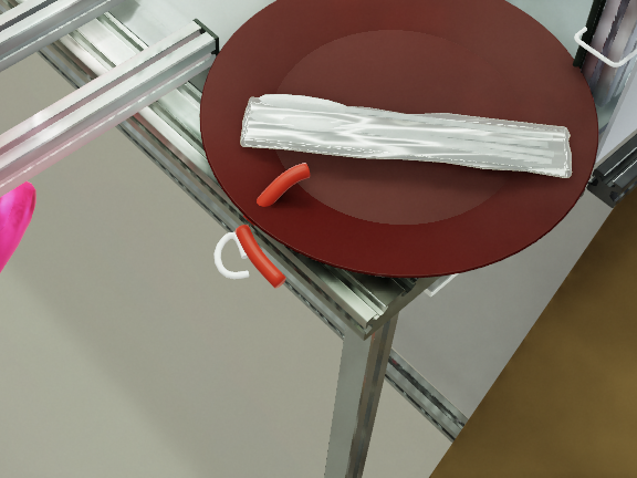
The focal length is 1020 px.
Find the real distance, not the image one, between point <256, 258> and the curved red cylinder at pixel <262, 262>. Reply in plain English.
Best guess: 0.7 cm.
From the viewpoint of this shot, is point <628, 196> under 71 cm away?
No.
Depth of the curved red cylinder at pixel <262, 262> from the viewer? Reply in plain English.
75.5 cm from the camera.
Tell me how far it is between point <617, 13> and point <353, 397>. Reply in plain English.
Somewhere around 39.0 cm.
hey which is further back, point <353, 397> or point <246, 240>
Reply in plain English.
Point <353, 397> is deeper.
Distance of point <499, 44> from the lens? Reply in plain English.
Roughly 89.2 cm.
